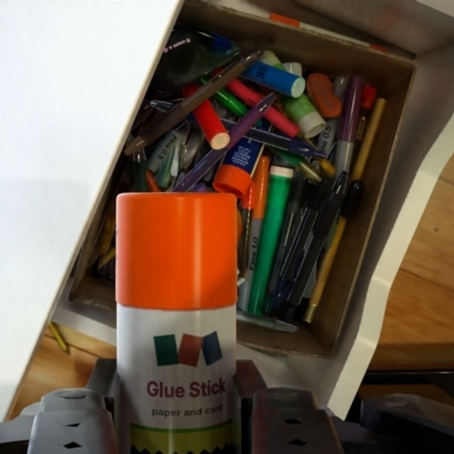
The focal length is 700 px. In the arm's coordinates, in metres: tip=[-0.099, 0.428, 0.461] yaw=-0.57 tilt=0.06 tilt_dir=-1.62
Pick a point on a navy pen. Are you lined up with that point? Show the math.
Navy pen: at (298, 147)
Going straight down, the gripper lands at: (152, 239)
Error right in the image ≈ 0.111 m
Error up in the image ≈ 0.073 m
Image right, in the arm's axes = (cos(yaw), sin(yaw)) = (cos(-0.57), sin(-0.57)) = (0.842, -0.540)
Image up, in the arm's axes = (-sin(yaw), cos(yaw)) = (0.540, 0.842)
Move = error right * image right + error up * image up = 0.111 * (0.842, -0.540) + 0.073 * (0.540, 0.842) = (0.133, 0.002) m
New position = tip + move = (-0.099, 0.428) + (0.133, 0.002) = (0.034, 0.430) m
Distance to move = sqrt(0.133^2 + 0.002^2) = 0.133 m
Lined up (within 0.02 m)? 0.133 >= 0.02, so no
